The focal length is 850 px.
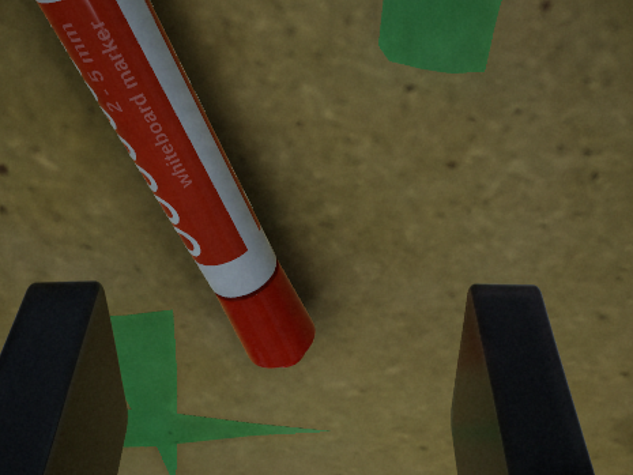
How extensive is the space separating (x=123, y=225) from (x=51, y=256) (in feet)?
0.07

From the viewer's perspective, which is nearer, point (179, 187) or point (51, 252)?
point (179, 187)

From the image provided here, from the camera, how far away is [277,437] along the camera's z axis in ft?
0.83

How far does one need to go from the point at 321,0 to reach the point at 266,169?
4.2 cm

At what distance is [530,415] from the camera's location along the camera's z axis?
7.1 centimetres

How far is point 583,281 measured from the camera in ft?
0.68

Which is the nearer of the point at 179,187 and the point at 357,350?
the point at 179,187

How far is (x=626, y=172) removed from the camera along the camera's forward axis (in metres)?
0.18

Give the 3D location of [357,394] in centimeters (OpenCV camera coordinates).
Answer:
(1.1, 4.4, 23.8)

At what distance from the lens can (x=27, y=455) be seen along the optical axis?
0.07m

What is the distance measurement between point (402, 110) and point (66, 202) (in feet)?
0.27

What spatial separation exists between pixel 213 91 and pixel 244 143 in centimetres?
1.4

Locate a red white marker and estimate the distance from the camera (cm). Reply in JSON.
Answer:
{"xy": [82, 7], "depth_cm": 14.6}

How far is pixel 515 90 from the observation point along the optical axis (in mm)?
173

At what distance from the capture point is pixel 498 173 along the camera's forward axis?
18.7 cm

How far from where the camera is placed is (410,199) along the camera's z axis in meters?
0.19

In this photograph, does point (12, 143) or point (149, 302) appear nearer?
point (12, 143)

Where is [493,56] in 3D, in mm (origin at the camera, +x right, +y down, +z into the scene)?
(35, -36, 168)
